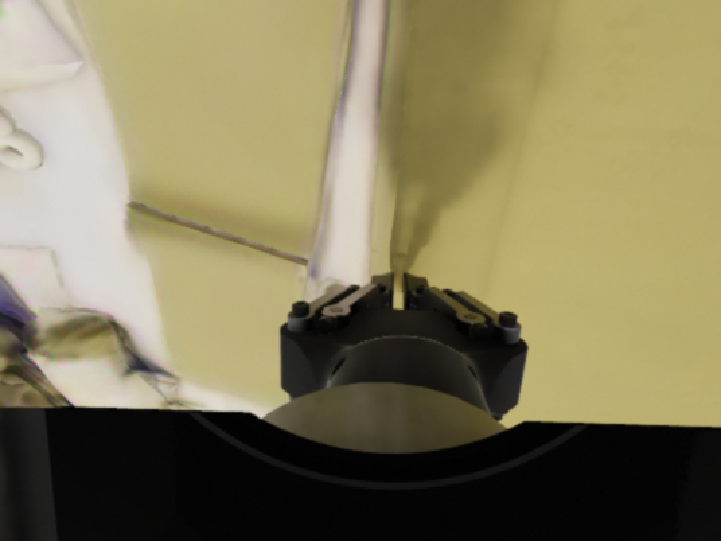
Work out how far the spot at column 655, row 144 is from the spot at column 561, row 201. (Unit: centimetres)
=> 6.0
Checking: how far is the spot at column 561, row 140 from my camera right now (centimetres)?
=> 20.4
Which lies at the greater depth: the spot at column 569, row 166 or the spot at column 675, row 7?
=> spot at column 569, row 166
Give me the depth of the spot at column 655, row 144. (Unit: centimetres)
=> 19.2
